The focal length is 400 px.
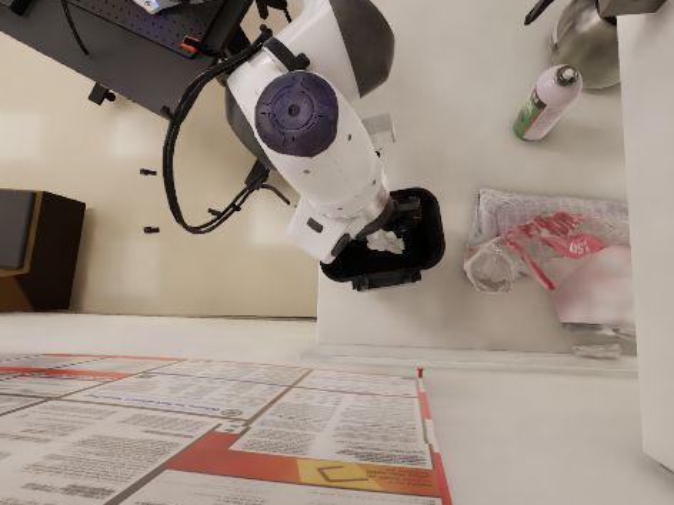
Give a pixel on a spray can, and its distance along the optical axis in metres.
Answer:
[560,92], 0.581 metres

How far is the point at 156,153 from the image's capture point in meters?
1.854

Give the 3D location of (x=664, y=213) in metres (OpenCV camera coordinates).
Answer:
(0.191, -0.023, 0.230)

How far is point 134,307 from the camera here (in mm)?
1786

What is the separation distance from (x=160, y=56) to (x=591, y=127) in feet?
3.170

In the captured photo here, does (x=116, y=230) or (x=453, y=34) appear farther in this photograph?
(x=116, y=230)

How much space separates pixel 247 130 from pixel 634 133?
30.5 centimetres

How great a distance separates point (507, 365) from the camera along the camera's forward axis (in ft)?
1.860

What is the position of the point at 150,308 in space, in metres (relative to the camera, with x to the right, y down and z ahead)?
(-0.815, 0.247, 1.773)

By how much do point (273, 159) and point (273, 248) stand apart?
1404 mm

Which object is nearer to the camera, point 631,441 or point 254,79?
point 631,441

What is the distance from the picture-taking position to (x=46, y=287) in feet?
5.457

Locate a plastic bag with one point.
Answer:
(549, 264)

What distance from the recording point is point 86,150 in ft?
6.292

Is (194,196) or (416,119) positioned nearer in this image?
(416,119)

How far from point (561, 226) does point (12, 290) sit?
5.960 feet

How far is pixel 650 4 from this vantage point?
232 millimetres

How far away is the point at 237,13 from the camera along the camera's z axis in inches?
37.64

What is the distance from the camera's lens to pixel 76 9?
103.6 cm
